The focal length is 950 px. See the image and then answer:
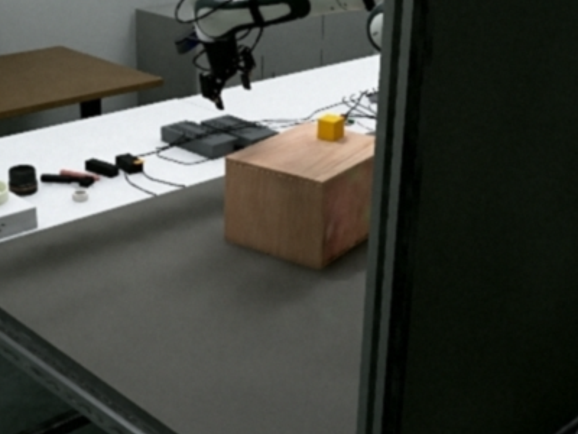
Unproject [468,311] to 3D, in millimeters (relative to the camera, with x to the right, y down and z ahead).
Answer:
(243, 128, 1309)

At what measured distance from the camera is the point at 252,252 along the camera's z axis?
85.08 inches

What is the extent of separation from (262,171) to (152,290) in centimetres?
35.9

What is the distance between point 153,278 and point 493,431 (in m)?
0.837

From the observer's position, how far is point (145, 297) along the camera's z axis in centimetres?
194.3

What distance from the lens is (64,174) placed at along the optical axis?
2.574m

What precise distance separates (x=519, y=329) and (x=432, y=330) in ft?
0.753

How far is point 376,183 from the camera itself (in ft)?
3.489

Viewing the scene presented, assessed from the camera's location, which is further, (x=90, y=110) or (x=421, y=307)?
(x=90, y=110)

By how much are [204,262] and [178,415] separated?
581 mm

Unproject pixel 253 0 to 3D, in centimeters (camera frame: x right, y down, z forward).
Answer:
(-6.7, -41.4, 179.7)

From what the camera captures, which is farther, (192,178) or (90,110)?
(90,110)

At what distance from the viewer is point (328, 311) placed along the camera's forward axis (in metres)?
1.917

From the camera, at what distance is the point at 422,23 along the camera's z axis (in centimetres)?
99.6

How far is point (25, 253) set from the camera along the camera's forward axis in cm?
211.2

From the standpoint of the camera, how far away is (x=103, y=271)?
2.046 meters

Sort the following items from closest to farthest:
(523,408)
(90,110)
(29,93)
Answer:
(523,408) → (29,93) → (90,110)
